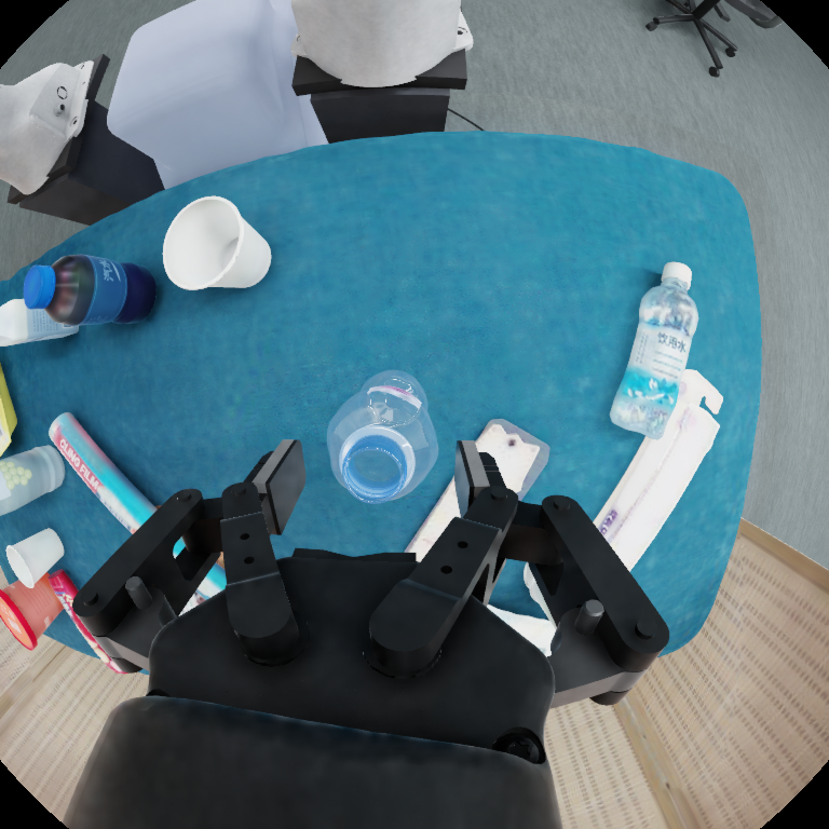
Must the jaws be moved left so they line up with the surface at (x=452, y=261)? Reply YES or NO. NO
Which way should I jog the tool to line it up with the white cup at (x=240, y=259), left or right? Tell me briefly. For the white cup at (x=240, y=259), it's left.
Tell me the up/down offset of the white cup at (x=240, y=259) relative to the end effector's line of sight in the wrist image. Tell me briefly. 3.6 inches up.
In the approach direction, what's the distance between the fingertips and the white cup at (x=240, y=259)? Tell me briefly. Still 5.0 inches.
Left or right: where is the plastic food wrap roll at (x=98, y=471) relative to the jaws? Tell me briefly. I'm going with left.
Could you work out how far sideways the hand must move to line up with the dark bottle at (x=84, y=279)? Tell me briefly. Approximately 9.7 inches to the left.
Guess how far the surface at (x=489, y=367) is from the lens. Tell me briefly. About 12.8 inches from the camera.
